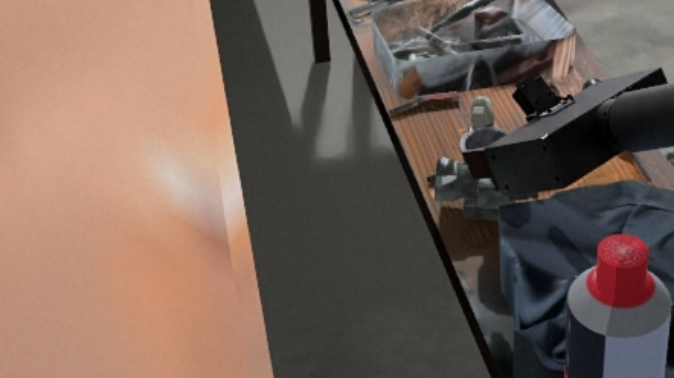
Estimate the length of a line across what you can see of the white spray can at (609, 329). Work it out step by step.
Real size ≈ 6.6 cm
Opposite edges: (566, 327), (669, 332)
Apparent size = √((669 − 566)² + (332 − 327)²) = 103 px
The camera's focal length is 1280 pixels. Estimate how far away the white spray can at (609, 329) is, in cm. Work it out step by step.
Depth = focal length × real size / apparent size = 1280 × 6.6 / 103 = 82.0 cm
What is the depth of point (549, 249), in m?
1.107
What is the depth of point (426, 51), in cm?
139.8
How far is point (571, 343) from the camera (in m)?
0.832
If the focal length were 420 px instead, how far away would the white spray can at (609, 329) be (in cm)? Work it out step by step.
Depth = focal length × real size / apparent size = 420 × 6.6 / 103 = 26.9 cm
